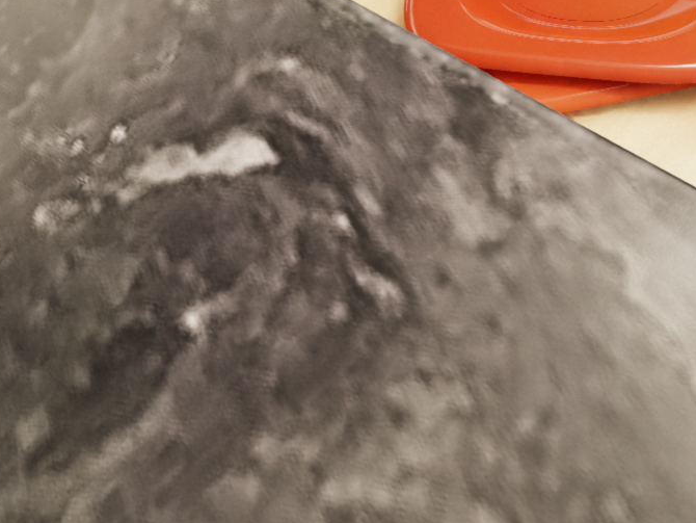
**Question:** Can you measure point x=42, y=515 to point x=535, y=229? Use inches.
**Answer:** 3.5

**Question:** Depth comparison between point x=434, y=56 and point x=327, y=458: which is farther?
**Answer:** point x=434, y=56

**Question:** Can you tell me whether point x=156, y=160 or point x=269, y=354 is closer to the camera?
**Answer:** point x=269, y=354

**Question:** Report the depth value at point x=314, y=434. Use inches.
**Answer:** 4.4

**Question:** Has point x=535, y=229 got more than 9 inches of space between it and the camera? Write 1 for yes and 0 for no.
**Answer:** 0

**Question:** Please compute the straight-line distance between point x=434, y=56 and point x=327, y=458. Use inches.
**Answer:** 2.9

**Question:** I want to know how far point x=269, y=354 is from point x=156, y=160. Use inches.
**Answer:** 1.8

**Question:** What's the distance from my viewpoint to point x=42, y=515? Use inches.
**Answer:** 4.7

